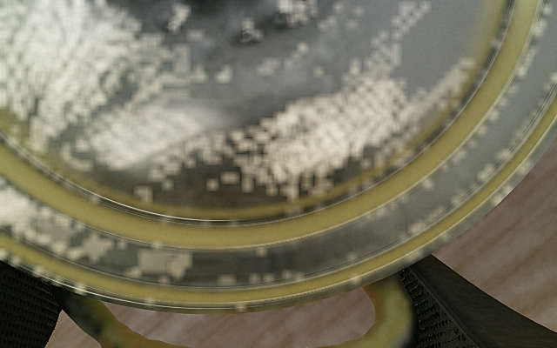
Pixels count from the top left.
Input: Pixel (155, 247) — depth? In centimeters, please. Roughly is fine.
Output: 10 centimetres.
Input: what is distance of pixel (546, 40) to the camera
In centimeters, please. Roughly is fine.
Output: 11 centimetres.
Input: Give me the depth of pixel (473, 1). In centimeters, please. Roughly is fine.
Output: 11 centimetres.
Input: How far back from the lens is pixel (546, 234)? In centimeters, please. Roughly is fine.
Output: 22 centimetres.
Input: Are the camera and pixel (44, 26) separated by more than 4 centimetres? True or false?
Output: True.
